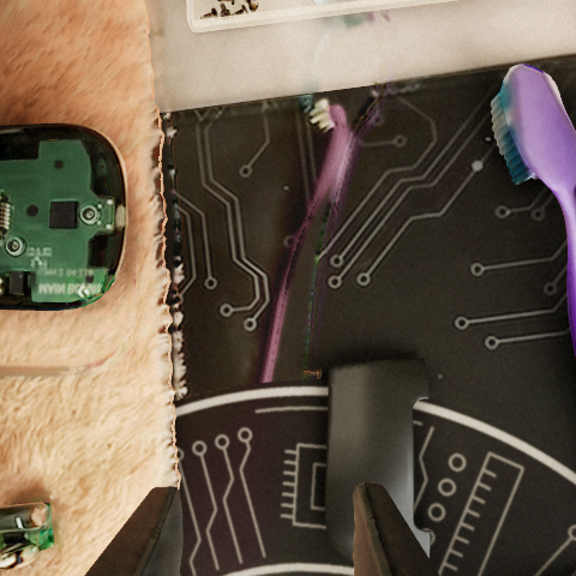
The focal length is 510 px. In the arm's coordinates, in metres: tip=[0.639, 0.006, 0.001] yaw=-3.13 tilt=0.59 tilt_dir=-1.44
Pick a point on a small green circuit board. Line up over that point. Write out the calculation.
Small green circuit board: at (16, 526)
Where the gripper would land: (285, 445)
Error right in the image ~ -0.071 m
Error up in the image ~ -0.020 m
Image right, in the arm's axes = (cos(yaw), sin(yaw)) = (cos(-3.13), sin(-3.13)) = (-1.000, -0.012)
Image up, in the arm's axes = (-sin(yaw), cos(yaw)) = (0.012, -1.000)
Move = error right * image right + error up * image up = -0.071 * (-1.000, -0.012) + (-0.020) * (0.012, -1.000) = (0.071, 0.021) m
Goal = tip + move = (0.639, 0.006) + (0.071, 0.021) = (0.710, 0.027) m
Length of the move = sqrt(0.071**2 + 0.021**2) = 0.074 m
Lined up to begin with (within 0.02 m)? 0.074 >= 0.02, so no
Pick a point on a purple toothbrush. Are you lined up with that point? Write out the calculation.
Purple toothbrush: at (540, 149)
Where the gripper would land: (285, 445)
Error right in the image ~ 0.066 m
Error up in the image ~ 0.080 m
Image right, in the arm's axes = (cos(yaw), sin(yaw)) = (cos(-3.13), sin(-3.13)) = (-1.000, -0.012)
Image up, in the arm's axes = (-sin(yaw), cos(yaw)) = (0.012, -1.000)
Move = error right * image right + error up * image up = 0.066 * (-1.000, -0.012) + 0.080 * (0.012, -1.000) = (-0.065, -0.081) m
Goal = tip + move = (0.639, 0.006) + (-0.065, -0.081) = (0.574, -0.075) m
Length of the move = sqrt((-0.065)**2 + (-0.081)**2) = 0.104 m
Lined up (within 0.02 m)? 0.104 >= 0.02, so no
